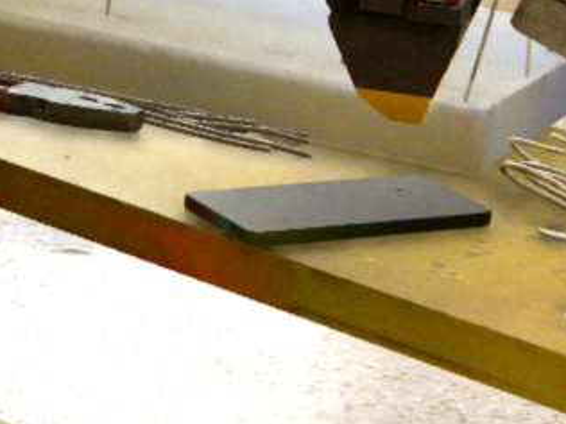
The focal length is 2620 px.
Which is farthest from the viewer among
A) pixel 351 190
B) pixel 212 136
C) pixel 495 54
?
pixel 495 54

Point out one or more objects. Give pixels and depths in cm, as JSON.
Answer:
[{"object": "red handled pliers", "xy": [81, 111], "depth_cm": 141.6}, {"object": "black phone", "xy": [258, 208], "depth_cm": 128.3}, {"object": "coiled white wire", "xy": [547, 176], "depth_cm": 134.0}]

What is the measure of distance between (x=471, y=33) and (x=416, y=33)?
0.426 meters

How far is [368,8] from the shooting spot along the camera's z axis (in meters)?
1.135

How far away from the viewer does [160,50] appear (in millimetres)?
1475

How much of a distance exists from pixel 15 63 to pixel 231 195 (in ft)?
0.870

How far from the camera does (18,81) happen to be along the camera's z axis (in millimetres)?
1452

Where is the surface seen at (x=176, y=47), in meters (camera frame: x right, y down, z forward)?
(-0.060, -0.093, 1.471)

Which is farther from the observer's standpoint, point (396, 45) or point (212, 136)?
point (212, 136)

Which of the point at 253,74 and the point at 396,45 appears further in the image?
the point at 253,74

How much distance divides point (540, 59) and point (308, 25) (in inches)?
5.46

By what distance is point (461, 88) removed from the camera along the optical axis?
4.746ft

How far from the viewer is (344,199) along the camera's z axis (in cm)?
131.3

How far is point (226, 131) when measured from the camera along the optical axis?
143.9 cm

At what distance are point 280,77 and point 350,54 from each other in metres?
0.274

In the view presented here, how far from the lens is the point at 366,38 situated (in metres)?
1.169

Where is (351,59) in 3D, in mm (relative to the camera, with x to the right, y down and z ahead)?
(31, -69, 1178)

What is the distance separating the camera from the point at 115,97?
1.455m
